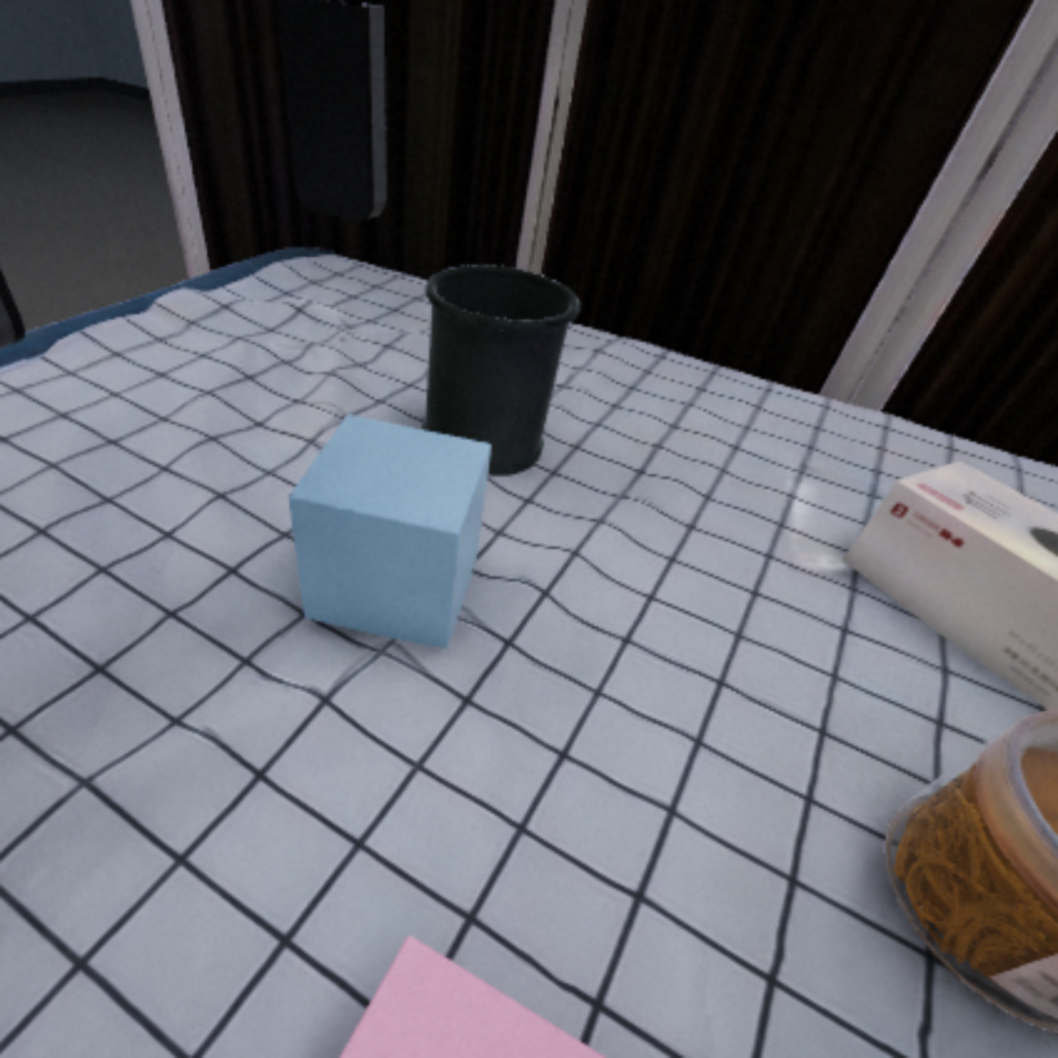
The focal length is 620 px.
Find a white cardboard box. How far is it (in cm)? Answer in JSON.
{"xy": [1031, 585], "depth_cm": 29.0}
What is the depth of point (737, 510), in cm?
39.6
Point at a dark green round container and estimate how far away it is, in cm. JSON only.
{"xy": [495, 308], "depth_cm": 39.6}
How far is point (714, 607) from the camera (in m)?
0.33
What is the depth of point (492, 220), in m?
0.85
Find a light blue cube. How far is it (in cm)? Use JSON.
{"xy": [350, 515], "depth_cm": 24.3}
